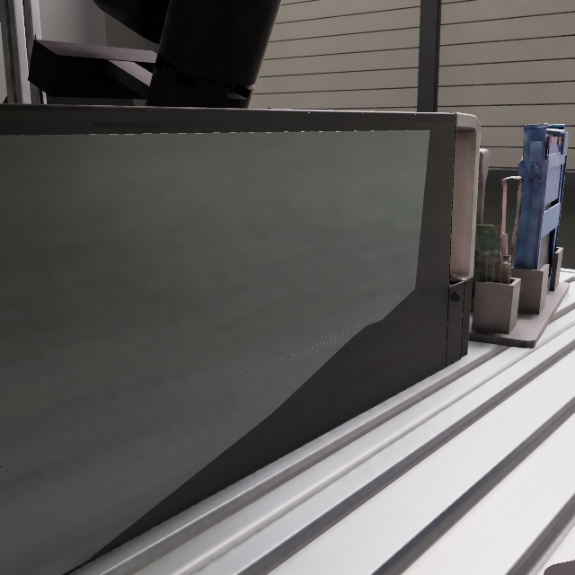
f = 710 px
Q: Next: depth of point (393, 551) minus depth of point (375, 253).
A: -4.8 inches.
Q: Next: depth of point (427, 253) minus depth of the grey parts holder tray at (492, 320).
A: -4.1 inches.
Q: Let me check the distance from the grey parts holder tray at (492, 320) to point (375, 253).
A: 7.6 inches.
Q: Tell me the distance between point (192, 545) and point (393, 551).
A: 3.2 inches.
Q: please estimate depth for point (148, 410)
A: 11.5 inches.
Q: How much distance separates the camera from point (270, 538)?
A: 11.7 inches.
